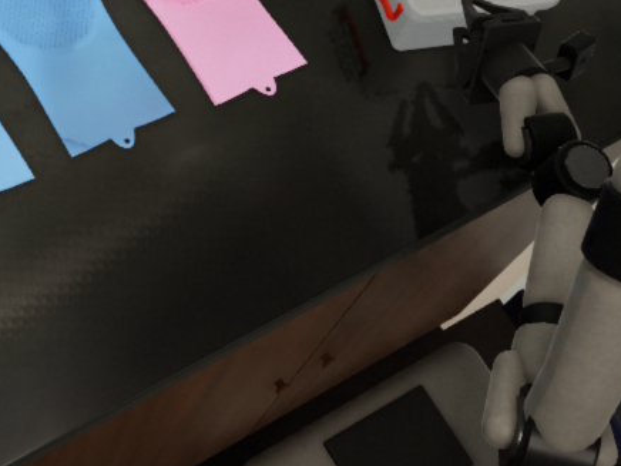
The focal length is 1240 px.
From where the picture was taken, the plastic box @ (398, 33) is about 1.42 m away.
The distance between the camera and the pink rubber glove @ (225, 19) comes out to 1.39 m.
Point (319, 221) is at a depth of 1.32 m.
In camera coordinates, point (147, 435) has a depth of 1.50 m.
